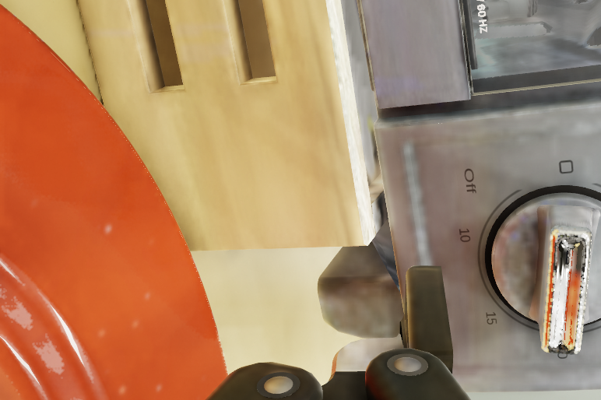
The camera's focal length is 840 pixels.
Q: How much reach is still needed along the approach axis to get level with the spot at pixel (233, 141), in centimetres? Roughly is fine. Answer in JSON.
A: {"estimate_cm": 5}
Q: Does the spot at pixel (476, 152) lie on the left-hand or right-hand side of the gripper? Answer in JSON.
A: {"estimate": "left"}
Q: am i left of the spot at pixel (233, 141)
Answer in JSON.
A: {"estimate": false}
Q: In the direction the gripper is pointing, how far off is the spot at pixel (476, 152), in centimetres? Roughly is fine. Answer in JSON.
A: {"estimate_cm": 4}
